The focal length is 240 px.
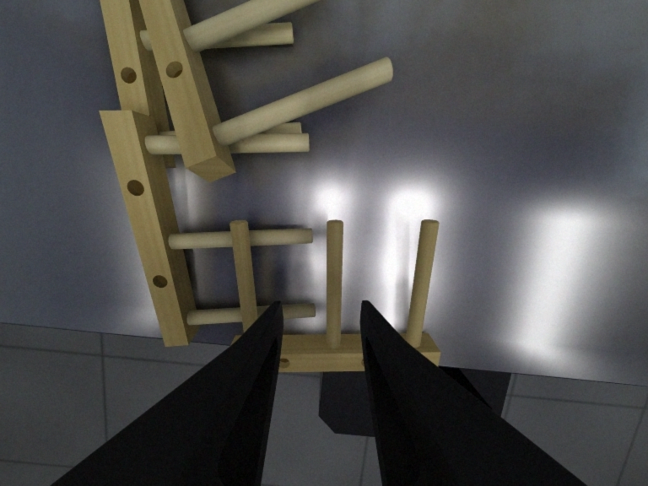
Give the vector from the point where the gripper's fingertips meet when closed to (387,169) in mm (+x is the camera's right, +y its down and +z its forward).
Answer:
(42, -78, 46)

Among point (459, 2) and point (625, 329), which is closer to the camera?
point (459, 2)

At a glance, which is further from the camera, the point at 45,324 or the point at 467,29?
the point at 45,324

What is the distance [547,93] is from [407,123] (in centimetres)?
8.6

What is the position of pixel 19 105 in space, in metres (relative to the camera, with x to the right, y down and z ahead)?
(-0.190, -0.086, 0.149)

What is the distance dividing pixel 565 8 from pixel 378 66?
0.138 m

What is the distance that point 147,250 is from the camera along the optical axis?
0.435 ft

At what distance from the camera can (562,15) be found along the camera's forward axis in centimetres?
13.9

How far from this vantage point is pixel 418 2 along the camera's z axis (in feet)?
0.453

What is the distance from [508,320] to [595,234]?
0.260 feet

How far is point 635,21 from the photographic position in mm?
139

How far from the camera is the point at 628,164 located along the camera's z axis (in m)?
0.151

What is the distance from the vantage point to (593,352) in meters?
0.171

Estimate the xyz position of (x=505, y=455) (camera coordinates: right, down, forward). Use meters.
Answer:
(0.029, 0.034, 0.038)

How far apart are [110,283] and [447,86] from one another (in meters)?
0.258

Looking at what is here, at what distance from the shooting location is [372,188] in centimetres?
15.5

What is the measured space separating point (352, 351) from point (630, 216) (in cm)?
20.3

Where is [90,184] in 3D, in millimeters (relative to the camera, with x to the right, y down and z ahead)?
(-153, -38, 156)

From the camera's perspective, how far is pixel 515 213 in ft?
0.514

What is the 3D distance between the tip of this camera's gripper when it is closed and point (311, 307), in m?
0.054

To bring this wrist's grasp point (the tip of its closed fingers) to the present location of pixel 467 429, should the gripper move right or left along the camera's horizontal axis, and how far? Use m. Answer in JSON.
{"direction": "right", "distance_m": 0.027}

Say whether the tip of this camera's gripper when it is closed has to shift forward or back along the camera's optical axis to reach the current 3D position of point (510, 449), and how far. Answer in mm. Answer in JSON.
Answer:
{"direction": "back", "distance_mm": 68}

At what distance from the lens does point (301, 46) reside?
14.2 centimetres

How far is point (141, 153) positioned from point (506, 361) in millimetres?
265
